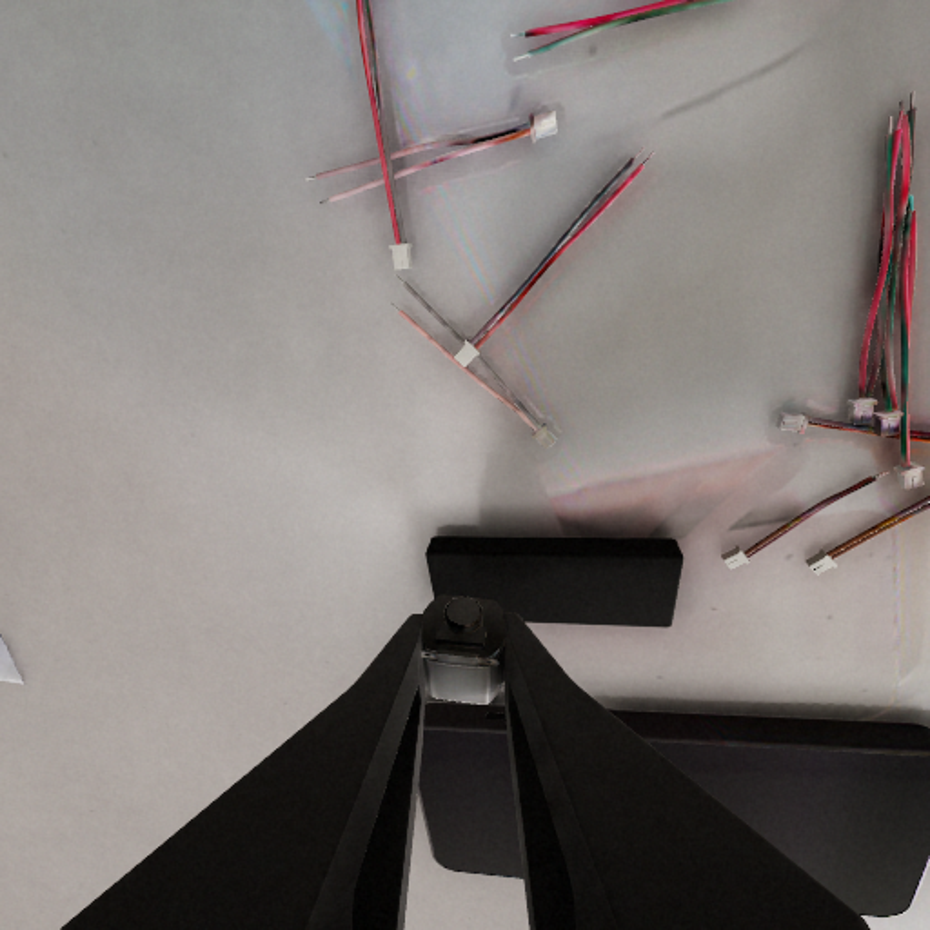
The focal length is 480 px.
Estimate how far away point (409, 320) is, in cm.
11.6
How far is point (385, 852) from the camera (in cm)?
8.0
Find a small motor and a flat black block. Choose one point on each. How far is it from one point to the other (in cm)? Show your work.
Small motor: pixel (474, 656), depth ≈ 9.8 cm
Flat black block: pixel (654, 565), depth ≈ 12.5 cm
Difference across the image ≈ 4.9 cm
Depth difference = 12.5 - 9.8 = 2.7 cm
Straight-line distance = √(difference across the image² + depth difference²) = √(4.9² + 2.7²) = 5.6 cm
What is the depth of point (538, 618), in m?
0.142
